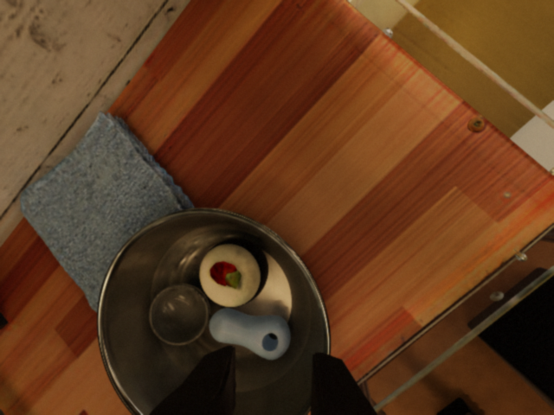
* **the sushi roll near column 226, row 273 observed depth:** 128 mm
* **the spot at pixel column 331, row 15 observed depth:** 148 mm
* **the spot at pixel column 466, row 381 observed depth:** 460 mm
